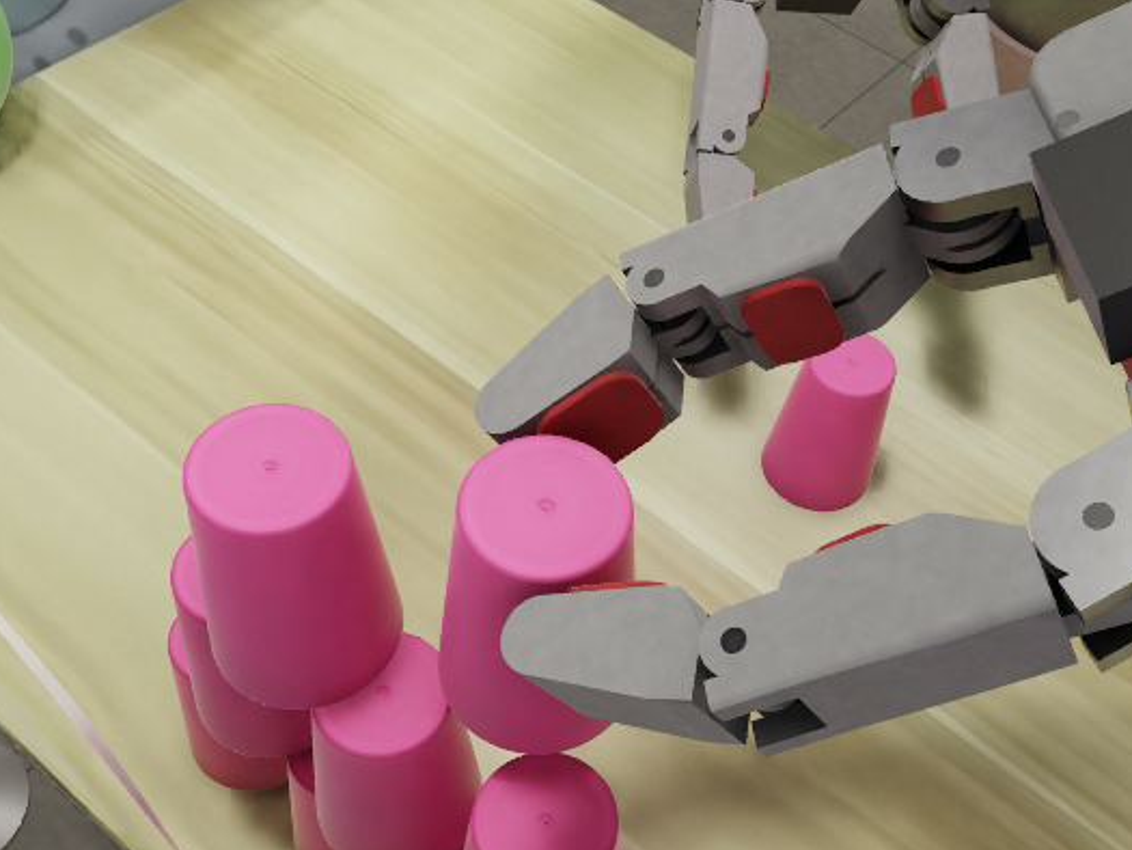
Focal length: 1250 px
1. Would a 10 cm slot accommodate the pink cup @ column 307, row 581 widthwise? Return JSON.
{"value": true}
